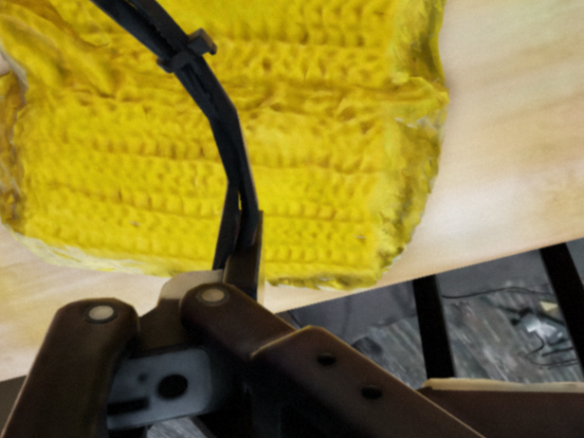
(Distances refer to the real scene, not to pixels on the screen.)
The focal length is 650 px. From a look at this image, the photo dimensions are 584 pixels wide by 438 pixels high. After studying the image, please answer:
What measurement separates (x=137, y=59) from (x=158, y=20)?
0.404ft

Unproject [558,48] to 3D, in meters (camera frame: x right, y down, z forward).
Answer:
(0.101, -0.064, 0.244)

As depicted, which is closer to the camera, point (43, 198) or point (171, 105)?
point (171, 105)

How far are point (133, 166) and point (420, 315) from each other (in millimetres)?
1064

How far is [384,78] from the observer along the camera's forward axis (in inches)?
9.72

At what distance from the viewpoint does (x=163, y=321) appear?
0.116 m

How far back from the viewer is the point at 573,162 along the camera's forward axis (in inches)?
10.93

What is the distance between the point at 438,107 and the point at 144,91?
4.54 inches

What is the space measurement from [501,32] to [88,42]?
15.4 cm

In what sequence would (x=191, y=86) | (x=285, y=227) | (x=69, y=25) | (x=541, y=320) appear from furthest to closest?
(x=541, y=320) → (x=285, y=227) → (x=69, y=25) → (x=191, y=86)

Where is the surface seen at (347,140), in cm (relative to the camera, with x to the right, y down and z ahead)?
(2.3, -3.2, 26.4)

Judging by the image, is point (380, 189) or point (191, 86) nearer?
point (191, 86)

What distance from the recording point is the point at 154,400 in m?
0.111

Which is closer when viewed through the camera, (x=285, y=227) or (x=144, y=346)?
(x=144, y=346)

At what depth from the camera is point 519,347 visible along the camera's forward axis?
1.860 m

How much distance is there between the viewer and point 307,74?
0.246m

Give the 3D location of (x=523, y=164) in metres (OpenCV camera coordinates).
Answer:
(0.100, -0.024, 0.279)

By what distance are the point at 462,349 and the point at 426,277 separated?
2.108ft

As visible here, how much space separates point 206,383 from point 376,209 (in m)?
0.183

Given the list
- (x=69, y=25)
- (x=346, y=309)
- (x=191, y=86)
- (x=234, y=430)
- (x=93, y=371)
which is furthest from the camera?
(x=346, y=309)

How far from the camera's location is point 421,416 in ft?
0.263

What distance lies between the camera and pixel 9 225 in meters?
0.298

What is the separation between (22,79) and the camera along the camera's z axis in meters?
0.250
